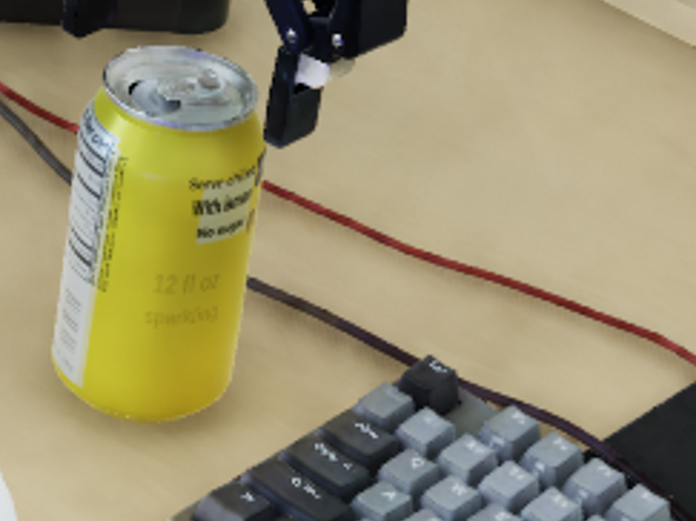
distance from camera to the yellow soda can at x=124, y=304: 1.148 meters
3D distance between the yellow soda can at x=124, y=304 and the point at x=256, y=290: 0.121 meters
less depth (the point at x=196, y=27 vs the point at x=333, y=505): The point at x=333, y=505
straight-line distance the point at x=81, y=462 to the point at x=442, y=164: 0.276 meters
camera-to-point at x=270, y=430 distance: 1.191 meters
